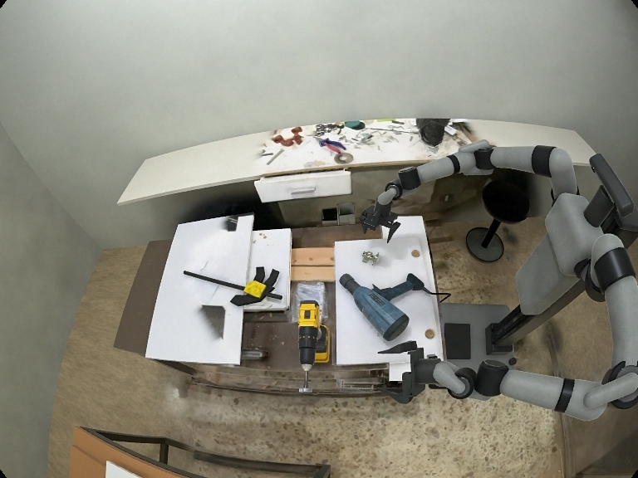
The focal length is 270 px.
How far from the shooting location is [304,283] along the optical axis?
1.004 meters

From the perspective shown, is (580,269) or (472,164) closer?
(580,269)

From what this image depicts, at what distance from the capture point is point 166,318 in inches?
35.55

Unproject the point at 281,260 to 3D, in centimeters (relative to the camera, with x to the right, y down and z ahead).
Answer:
(-14.3, 8.3, 101.6)

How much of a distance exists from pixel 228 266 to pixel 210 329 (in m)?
0.258

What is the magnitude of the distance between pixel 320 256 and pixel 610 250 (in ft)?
3.093

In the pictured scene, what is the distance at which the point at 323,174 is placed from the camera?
1111 mm

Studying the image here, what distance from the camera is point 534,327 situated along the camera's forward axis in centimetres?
85.0

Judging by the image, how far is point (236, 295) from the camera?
913mm

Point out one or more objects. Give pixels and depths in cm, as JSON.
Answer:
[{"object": "black round stool", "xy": [512, 200], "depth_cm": 135.0}, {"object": "yellow black cordless drill", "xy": [315, 348], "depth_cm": 65.8}, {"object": "wide white panel", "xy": [185, 320], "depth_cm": 88.9}, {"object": "yellow black bar clamp", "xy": [257, 295], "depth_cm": 89.6}, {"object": "white drawer", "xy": [303, 186], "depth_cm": 115.7}]

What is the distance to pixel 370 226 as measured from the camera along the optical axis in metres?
0.819

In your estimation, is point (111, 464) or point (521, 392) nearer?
point (521, 392)

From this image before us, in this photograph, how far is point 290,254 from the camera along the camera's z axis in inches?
41.32

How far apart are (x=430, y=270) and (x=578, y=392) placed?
0.720 meters

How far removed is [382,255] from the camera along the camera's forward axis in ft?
3.307

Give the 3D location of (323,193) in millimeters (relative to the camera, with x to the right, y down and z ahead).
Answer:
(20, -201, 1190)

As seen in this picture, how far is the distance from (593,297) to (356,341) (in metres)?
0.701
